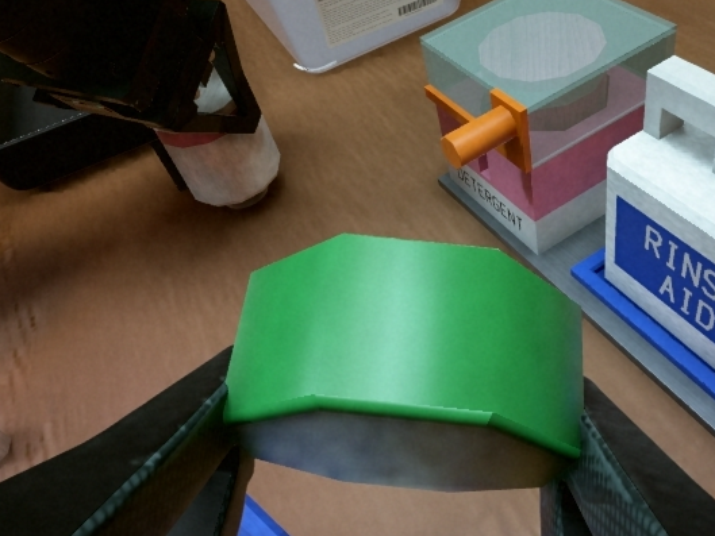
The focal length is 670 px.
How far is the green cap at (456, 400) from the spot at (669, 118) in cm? 23.2
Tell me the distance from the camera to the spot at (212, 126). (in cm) 35.7
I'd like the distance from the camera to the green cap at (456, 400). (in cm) 7.1
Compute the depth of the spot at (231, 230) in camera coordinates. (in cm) 43.2
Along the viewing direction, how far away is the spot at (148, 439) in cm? 7.2
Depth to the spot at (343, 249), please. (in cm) 8.0
